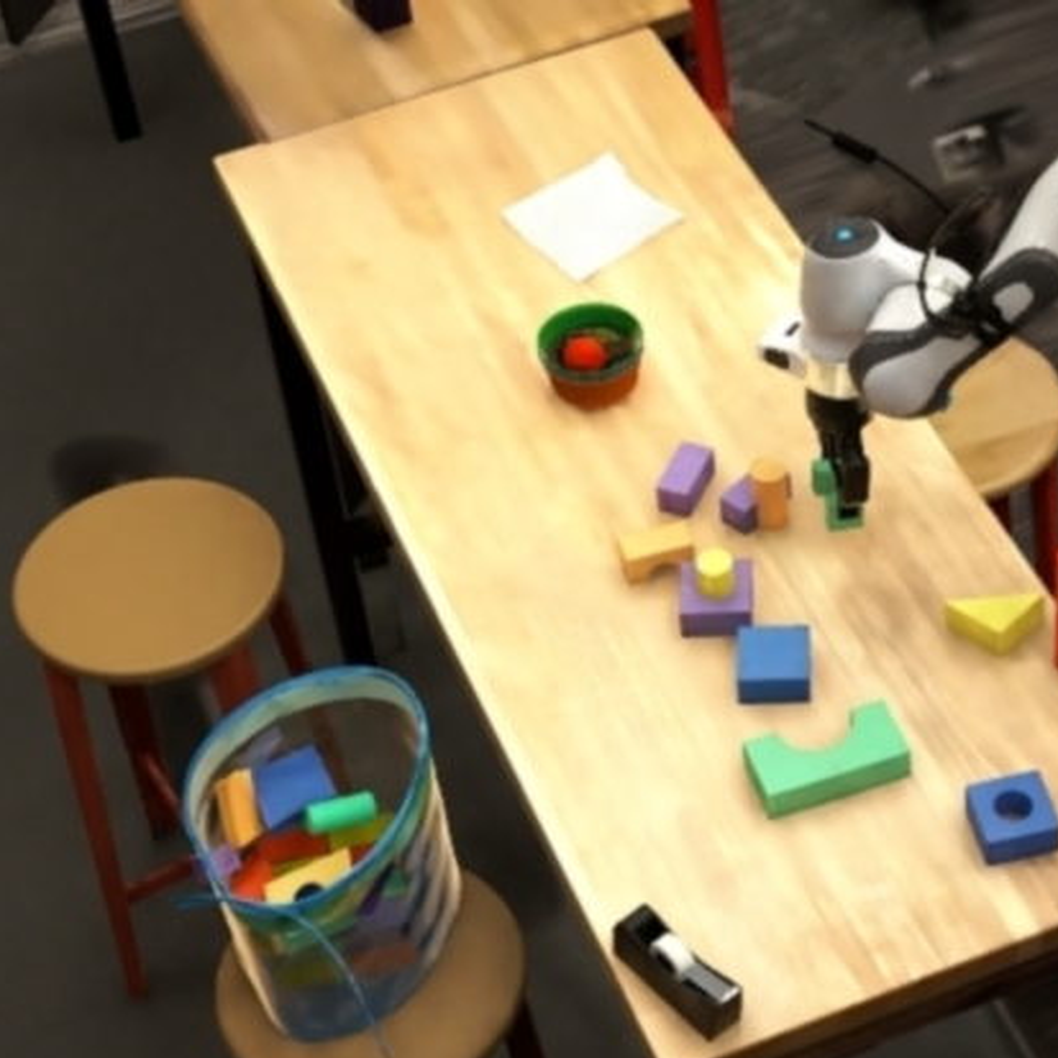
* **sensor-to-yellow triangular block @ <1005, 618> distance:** 9.6 ft.
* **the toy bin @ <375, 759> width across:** 0.9 ft.
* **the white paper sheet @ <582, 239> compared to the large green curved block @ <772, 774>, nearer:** The large green curved block.
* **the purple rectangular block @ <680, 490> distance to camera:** 10.1 ft.
